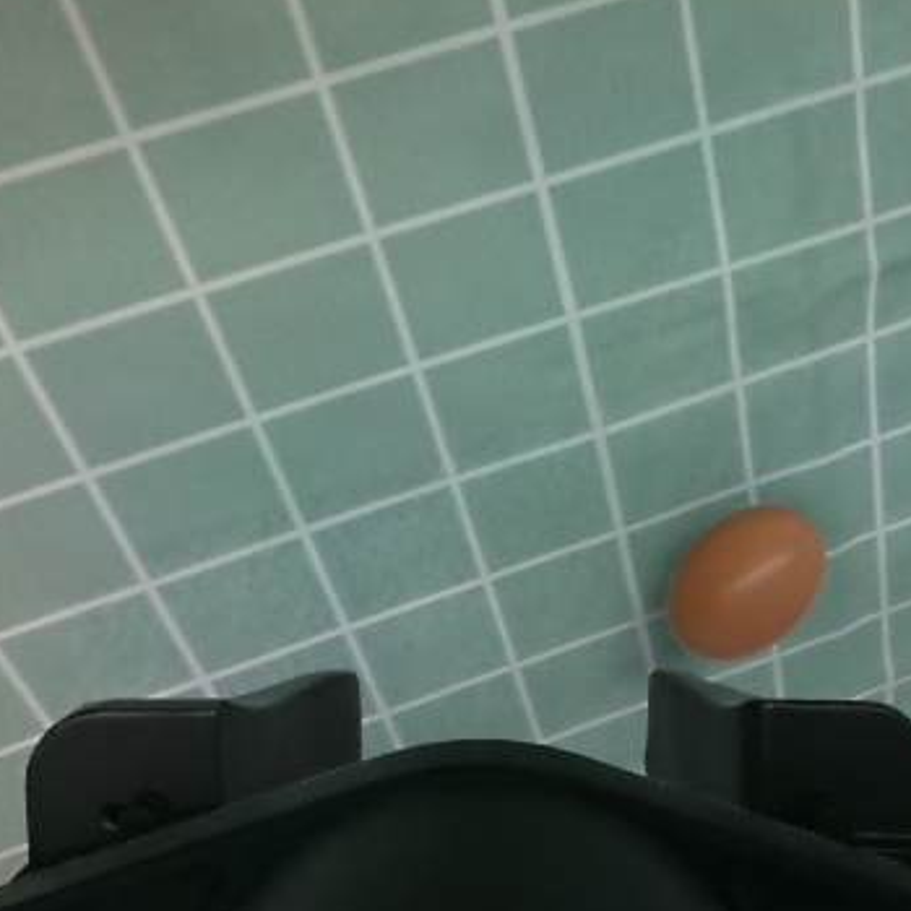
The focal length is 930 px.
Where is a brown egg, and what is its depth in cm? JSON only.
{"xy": [750, 568], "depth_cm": 28.3}
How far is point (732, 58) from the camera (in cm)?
24.6
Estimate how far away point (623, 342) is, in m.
0.276
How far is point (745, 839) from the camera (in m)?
0.091
